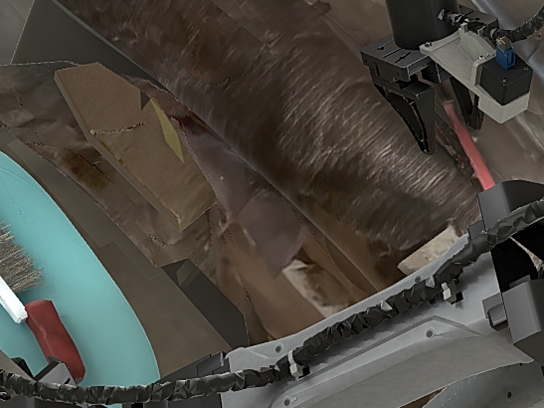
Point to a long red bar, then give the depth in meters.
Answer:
(462, 133), 1.522 meters

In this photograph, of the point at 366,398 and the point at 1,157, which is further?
the point at 1,157

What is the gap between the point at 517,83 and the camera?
137.7 cm

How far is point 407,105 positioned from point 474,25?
0.380ft

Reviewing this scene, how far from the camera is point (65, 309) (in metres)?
1.29

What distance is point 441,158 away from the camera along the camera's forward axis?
151.9cm

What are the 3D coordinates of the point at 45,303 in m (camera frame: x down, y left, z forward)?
(0.069, 0.159, 1.271)

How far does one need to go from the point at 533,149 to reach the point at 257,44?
254 millimetres

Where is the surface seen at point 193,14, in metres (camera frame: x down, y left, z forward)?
(-0.163, 0.068, 1.562)

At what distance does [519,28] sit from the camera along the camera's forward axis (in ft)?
4.46

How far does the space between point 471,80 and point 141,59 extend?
347mm

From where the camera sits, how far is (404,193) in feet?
4.96

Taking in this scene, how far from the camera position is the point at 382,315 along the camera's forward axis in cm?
92.4

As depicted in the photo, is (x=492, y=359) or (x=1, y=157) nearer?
(x=492, y=359)

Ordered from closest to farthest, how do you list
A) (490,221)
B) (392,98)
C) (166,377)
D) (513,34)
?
(490,221)
(166,377)
(513,34)
(392,98)

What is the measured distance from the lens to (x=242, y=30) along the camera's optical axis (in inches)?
61.08

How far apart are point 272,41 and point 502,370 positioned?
61.5 centimetres

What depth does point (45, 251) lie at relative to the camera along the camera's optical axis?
4.310ft
